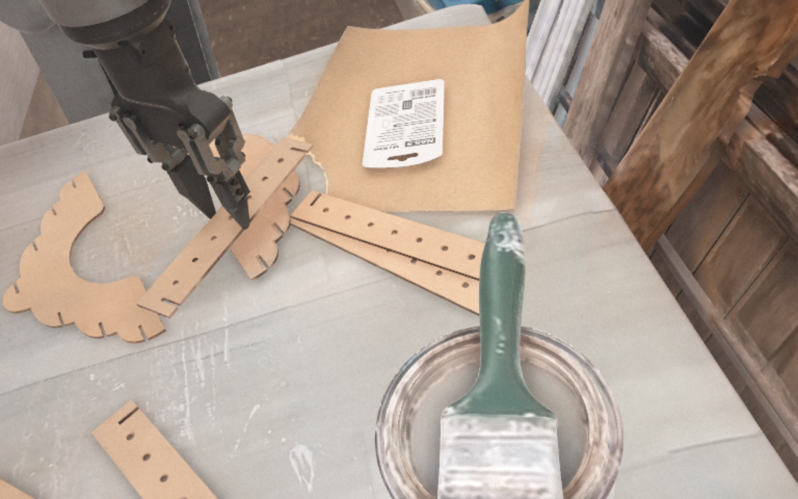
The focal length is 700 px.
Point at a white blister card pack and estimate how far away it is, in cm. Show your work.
Location: (411, 110)
Opposite edges: (367, 122), (443, 124)
Size in pixels = sqrt((443 - 367)^2 + (124 - 122)^2) = 76 px
True size ≈ 7.4 cm
Depth = focal length * true size / size in pixels = 700 * 7.4 / 76 = 68.2 cm
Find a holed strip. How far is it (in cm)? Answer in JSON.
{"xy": [206, 257], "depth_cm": 54.7}
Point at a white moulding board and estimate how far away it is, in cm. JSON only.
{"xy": [548, 92], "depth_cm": 119.5}
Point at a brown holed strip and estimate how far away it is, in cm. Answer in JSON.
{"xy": [156, 469], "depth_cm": 47.2}
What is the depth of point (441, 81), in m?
0.687
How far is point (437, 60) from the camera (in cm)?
72.9
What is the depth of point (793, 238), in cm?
73.8
